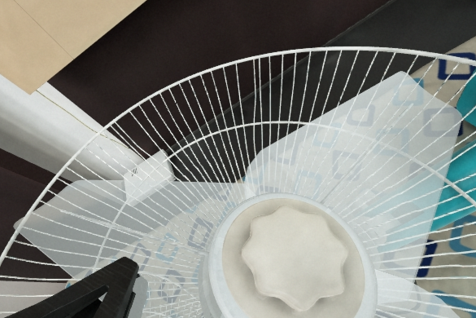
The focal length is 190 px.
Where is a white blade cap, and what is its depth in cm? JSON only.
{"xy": [288, 265], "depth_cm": 6.7}
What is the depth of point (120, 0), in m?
0.297
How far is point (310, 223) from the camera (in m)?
0.074
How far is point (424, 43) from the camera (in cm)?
46.3
